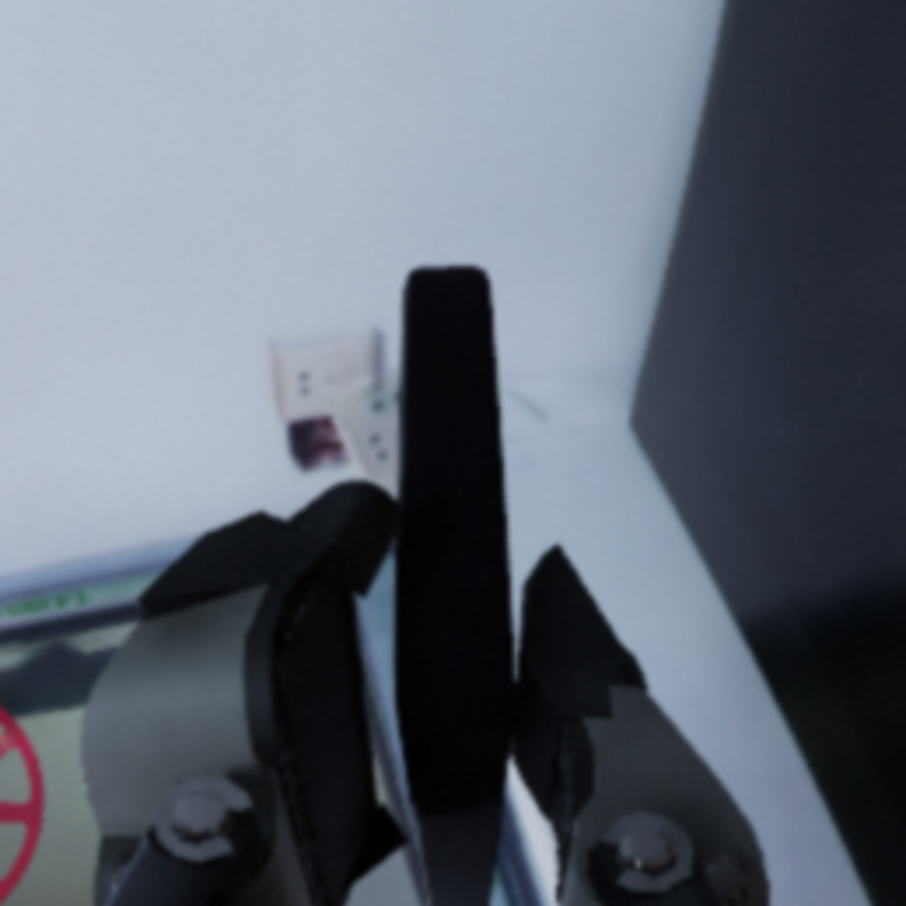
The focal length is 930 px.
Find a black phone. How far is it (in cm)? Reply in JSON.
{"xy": [456, 841], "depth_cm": 14.5}
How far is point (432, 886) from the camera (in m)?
0.173
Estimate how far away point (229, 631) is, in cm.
8.6
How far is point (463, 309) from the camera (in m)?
0.139
